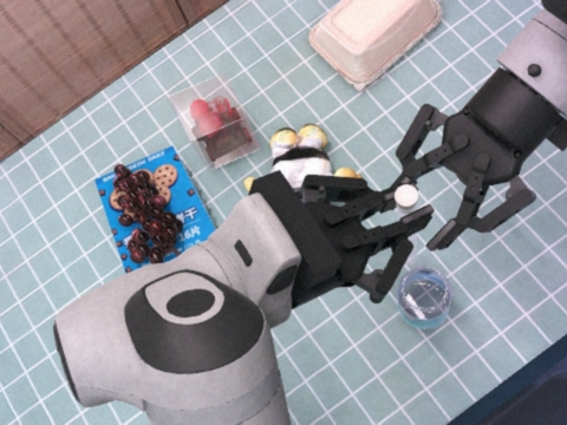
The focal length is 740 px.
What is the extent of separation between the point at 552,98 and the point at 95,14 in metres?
1.181

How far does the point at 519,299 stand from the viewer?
95.0cm

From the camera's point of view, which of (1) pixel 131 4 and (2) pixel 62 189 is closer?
(2) pixel 62 189

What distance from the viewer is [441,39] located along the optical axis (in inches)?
42.82

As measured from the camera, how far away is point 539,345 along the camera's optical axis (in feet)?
3.042

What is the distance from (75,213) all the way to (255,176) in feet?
0.906

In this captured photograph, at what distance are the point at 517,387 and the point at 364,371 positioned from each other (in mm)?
187

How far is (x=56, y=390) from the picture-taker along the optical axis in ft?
3.311

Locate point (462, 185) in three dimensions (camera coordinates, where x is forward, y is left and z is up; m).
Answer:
(1.011, -0.242, 0.036)

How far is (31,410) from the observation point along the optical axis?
1006 mm

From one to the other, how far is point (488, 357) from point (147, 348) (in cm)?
58.5

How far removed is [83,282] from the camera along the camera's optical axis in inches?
41.52

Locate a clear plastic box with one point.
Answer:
(209, 108)

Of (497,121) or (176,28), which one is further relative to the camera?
(176,28)

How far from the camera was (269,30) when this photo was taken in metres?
1.141

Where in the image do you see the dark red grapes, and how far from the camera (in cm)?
[137,204], 98.9 cm

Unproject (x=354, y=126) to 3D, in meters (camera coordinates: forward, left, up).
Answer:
(1.065, -0.102, 0.123)

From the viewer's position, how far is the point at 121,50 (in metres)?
1.719

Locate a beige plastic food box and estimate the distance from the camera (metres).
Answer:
(364, 34), 1.049 metres

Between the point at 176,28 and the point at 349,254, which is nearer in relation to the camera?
the point at 349,254

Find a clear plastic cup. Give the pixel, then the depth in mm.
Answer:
(423, 287), 969 mm
